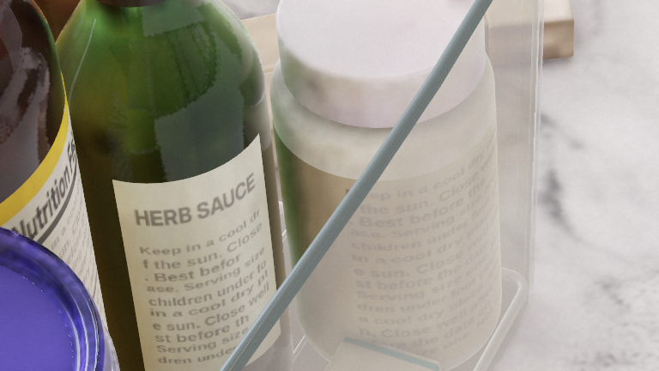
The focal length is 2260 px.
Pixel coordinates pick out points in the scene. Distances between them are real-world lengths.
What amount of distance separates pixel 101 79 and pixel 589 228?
17.3 centimetres

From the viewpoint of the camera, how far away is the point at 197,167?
1.594ft

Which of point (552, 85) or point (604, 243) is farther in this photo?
point (552, 85)

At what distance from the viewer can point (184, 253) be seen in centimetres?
50.1

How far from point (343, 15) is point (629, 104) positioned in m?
0.153

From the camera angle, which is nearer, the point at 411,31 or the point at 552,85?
the point at 411,31

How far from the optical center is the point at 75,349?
15.49 inches

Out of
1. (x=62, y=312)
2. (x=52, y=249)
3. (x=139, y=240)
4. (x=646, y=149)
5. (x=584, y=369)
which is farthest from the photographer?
(x=646, y=149)

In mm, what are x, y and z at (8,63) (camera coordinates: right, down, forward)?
(-63, -24, 439)

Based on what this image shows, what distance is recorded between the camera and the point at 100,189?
492 millimetres

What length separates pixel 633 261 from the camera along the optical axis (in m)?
0.590

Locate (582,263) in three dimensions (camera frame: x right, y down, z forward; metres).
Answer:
(0.066, 0.020, 0.590)

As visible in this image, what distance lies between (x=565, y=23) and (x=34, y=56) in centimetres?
23.3

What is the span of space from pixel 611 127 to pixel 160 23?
0.635 feet

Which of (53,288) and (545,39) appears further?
(545,39)

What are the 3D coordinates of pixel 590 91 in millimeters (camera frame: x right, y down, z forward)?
(74, -27, 639)

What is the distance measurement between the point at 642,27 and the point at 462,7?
0.540 ft

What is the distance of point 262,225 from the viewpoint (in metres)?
0.512

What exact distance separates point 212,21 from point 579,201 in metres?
0.161

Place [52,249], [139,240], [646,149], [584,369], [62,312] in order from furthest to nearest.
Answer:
[646,149] → [584,369] → [139,240] → [52,249] → [62,312]

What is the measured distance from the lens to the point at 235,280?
513 mm

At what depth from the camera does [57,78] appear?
0.452m

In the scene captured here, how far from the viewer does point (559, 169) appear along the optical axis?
24.27 inches
